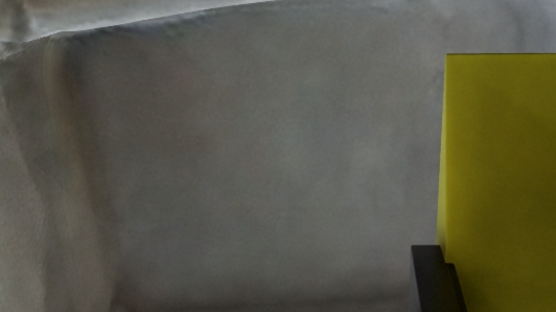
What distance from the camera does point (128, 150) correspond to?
30.8 centimetres

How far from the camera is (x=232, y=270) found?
0.319m

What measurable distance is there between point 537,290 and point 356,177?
0.515 ft

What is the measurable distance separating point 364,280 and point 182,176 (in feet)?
0.239

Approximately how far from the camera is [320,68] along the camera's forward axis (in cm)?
29.6

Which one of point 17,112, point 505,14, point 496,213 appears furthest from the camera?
point 505,14

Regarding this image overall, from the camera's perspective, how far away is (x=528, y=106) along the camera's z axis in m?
0.150

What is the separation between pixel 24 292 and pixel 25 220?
2.0cm

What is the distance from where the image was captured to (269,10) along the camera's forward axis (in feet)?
0.956

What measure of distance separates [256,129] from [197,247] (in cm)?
4.8

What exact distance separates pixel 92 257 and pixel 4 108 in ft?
0.238

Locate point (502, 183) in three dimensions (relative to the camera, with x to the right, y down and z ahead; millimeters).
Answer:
(38, 5, 151)

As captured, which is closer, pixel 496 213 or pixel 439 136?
pixel 496 213

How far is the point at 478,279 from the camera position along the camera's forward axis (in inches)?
5.96

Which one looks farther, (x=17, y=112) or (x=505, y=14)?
(x=505, y=14)

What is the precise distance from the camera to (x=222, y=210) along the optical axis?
0.312 m

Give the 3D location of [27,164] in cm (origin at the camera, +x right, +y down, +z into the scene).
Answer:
(-7.2, 0.2, 26.3)

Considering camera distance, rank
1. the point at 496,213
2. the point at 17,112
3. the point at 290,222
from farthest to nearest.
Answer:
1. the point at 290,222
2. the point at 17,112
3. the point at 496,213

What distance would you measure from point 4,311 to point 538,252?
0.152 metres

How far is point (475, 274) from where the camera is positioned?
0.151 m

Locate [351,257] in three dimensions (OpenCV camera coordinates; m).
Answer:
(0.026, 0.035, 0.314)

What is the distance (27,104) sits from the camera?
261mm
